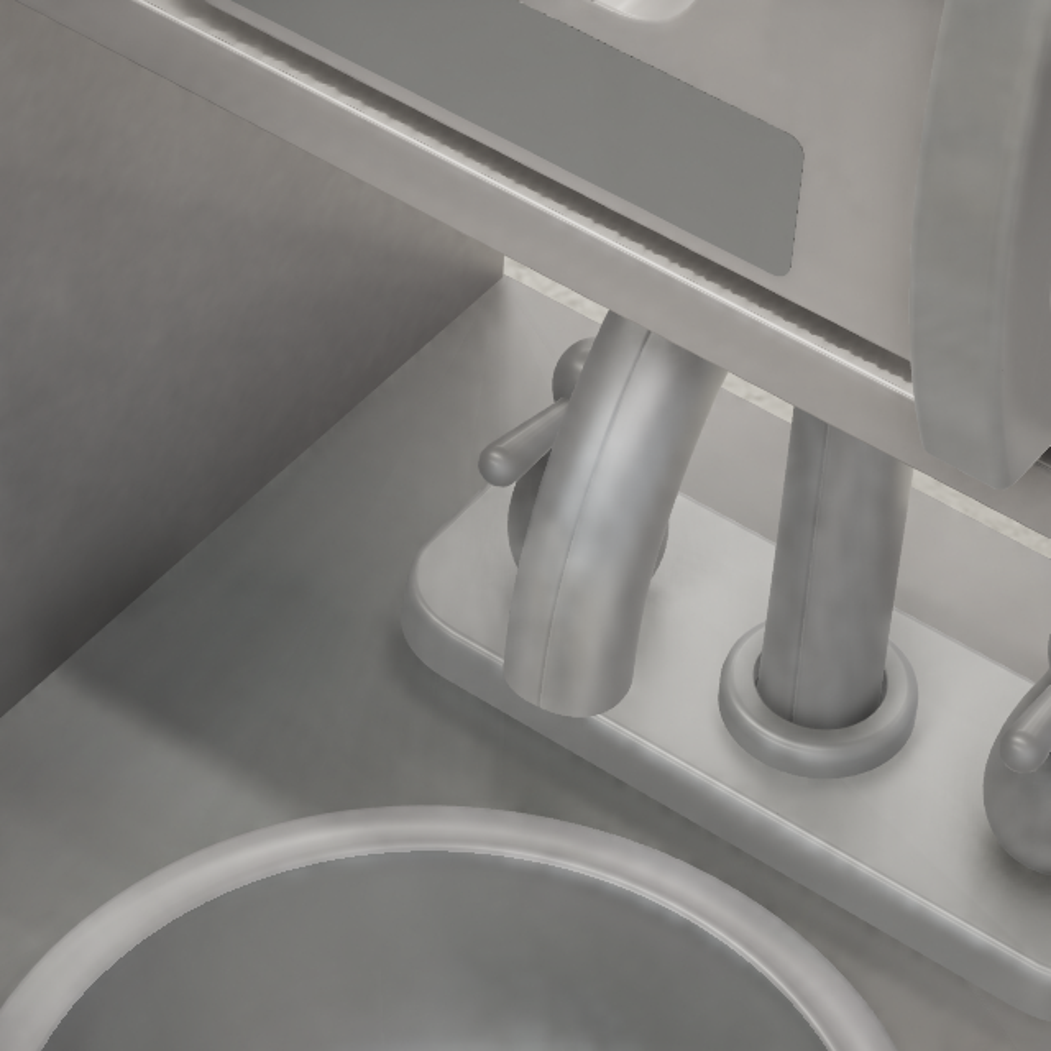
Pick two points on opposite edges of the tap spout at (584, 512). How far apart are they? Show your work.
Actual span ≈ 1.9 cm
Edge pixels: (536, 497), (663, 537)
Span in pixels = √((663 − 536)² + (537 − 497)²) = 133 px
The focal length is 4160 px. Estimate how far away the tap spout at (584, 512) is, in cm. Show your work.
Depth = focal length × actual span ÷ span in pixels = 4160 × 1.9 ÷ 133 = 59.4 cm
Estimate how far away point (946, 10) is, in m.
0.418
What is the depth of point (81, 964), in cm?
70.4
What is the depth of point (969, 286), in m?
0.441
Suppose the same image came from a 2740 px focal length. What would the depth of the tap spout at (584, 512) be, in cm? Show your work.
Depth = focal length × actual span ÷ span in pixels = 2740 × 1.9 ÷ 133 = 39.1 cm
